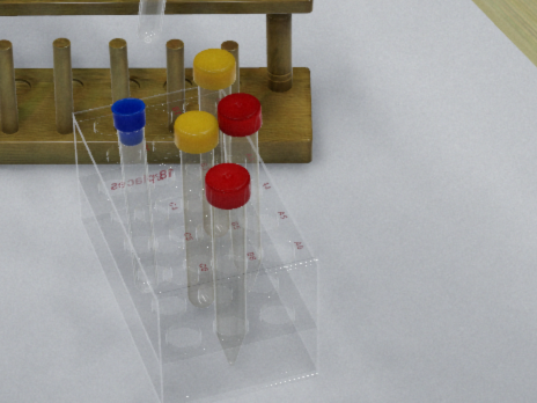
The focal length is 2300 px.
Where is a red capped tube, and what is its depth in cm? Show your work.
Location: (229, 250)
Edges: (212, 238), (246, 238)
Apparent size = 246 - 212 = 34 px
Real size ≈ 1.6 cm
Depth = focal length * real size / apparent size = 2300 * 1.6 / 34 = 108.2 cm
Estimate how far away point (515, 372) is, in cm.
111.5
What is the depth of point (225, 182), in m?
1.039
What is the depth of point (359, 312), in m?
1.152
